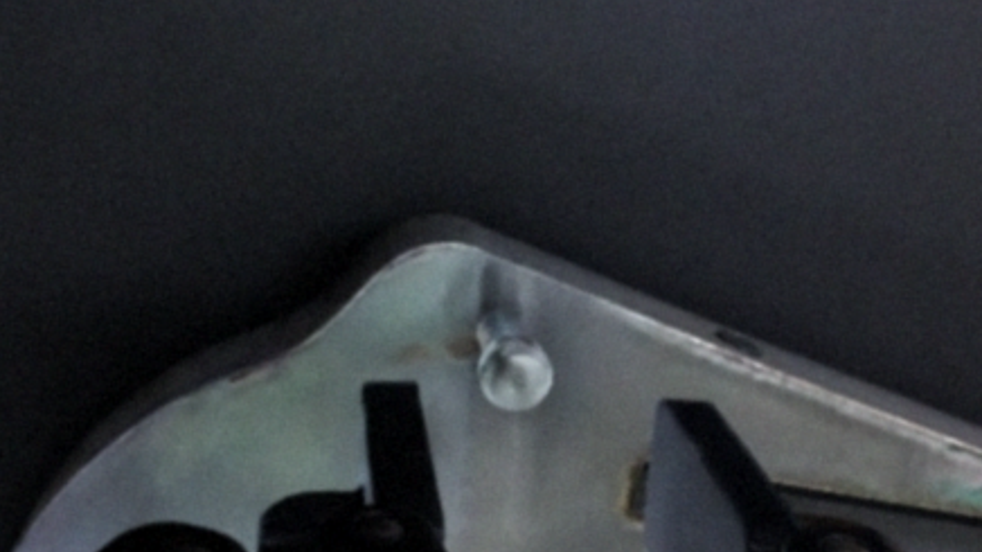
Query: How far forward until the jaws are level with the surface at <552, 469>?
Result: About 0.054 m
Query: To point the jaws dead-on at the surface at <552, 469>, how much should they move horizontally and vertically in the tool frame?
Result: 0.015 m to the right, 0.030 m down
